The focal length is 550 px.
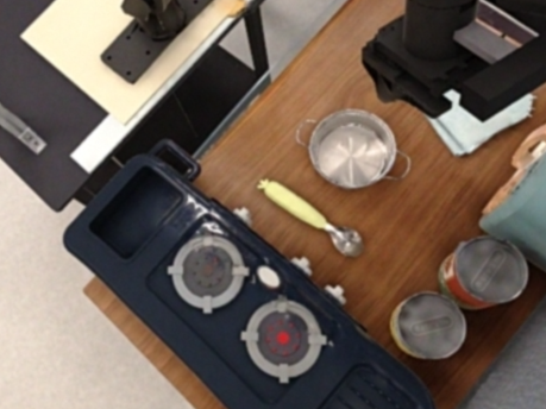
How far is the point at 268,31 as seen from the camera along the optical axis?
4.992 ft

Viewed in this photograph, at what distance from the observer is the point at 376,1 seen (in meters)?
0.75

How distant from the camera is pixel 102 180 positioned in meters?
1.25

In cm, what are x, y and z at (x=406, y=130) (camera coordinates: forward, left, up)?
(70.0, -16.3, 9.2)

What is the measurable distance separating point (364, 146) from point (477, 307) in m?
0.22

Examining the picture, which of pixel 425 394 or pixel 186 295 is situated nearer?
pixel 425 394

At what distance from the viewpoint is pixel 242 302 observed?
617mm

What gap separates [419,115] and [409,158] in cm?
5.8

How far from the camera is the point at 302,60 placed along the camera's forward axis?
0.73 m

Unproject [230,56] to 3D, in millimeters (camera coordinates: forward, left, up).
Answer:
(1325, 105, 361)

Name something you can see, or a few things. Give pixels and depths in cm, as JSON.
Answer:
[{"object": "silver metal pot", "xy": [347, 151], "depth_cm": 69.5}, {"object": "dark blue toy stove", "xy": [306, 362], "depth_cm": 59.1}, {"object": "tomato sauce can", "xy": [496, 260], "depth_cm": 57.7}, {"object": "spoon", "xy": [344, 239], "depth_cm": 65.4}]

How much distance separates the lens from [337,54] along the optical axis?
73.4 cm

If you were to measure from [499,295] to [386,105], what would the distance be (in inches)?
10.55

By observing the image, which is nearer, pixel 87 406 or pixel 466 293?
pixel 466 293

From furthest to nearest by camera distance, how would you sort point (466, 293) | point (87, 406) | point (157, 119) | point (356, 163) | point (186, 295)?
point (87, 406) > point (157, 119) > point (356, 163) > point (186, 295) > point (466, 293)

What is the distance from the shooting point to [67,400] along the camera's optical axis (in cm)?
130.0

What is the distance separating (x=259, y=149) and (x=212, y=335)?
0.797 feet

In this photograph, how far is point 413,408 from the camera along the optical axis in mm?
578
